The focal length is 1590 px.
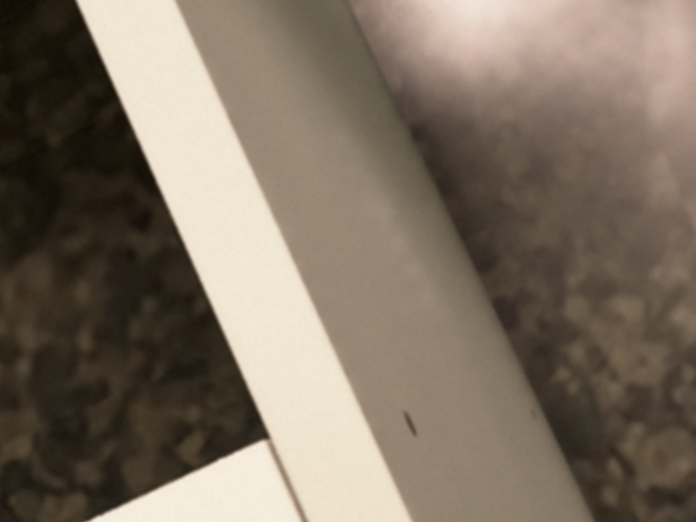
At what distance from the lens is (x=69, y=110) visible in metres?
0.481

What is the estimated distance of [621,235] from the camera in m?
0.444

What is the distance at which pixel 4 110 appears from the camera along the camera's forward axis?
19.12 inches

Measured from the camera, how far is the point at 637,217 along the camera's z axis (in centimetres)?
44.4

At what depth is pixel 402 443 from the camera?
21.6 cm

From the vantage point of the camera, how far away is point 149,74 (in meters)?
0.210

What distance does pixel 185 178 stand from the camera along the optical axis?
0.207 metres
